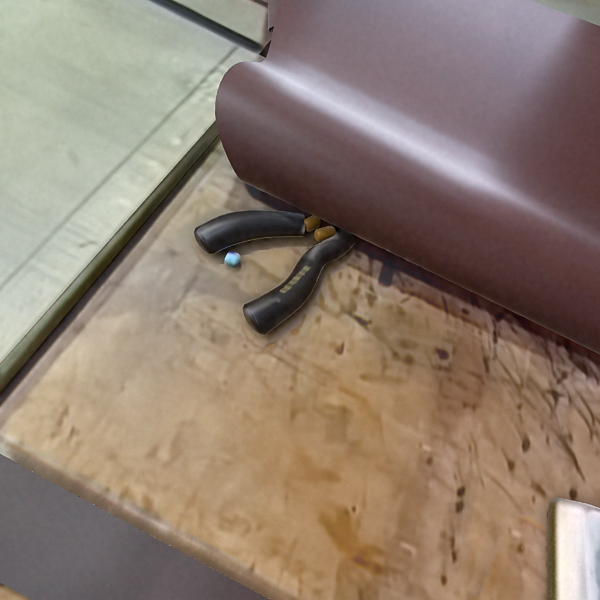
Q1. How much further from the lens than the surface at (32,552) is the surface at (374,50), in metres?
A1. Just about 0.224 metres.

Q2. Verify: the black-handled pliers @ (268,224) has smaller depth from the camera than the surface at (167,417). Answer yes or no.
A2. No.

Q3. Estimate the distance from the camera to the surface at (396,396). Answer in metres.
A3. 0.300 metres from the camera.

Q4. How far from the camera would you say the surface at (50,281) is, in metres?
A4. It's 0.265 metres away.

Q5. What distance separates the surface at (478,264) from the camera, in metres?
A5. Roughly 0.294 metres from the viewpoint.

